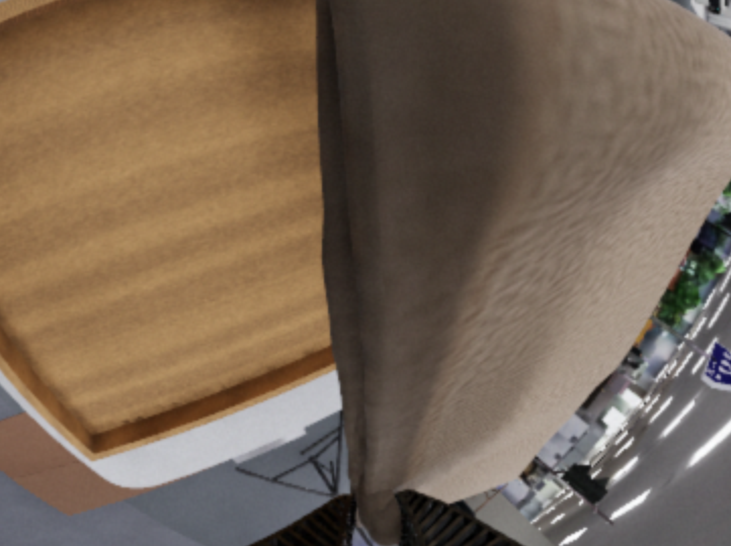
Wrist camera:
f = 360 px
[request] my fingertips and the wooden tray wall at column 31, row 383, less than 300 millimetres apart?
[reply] yes
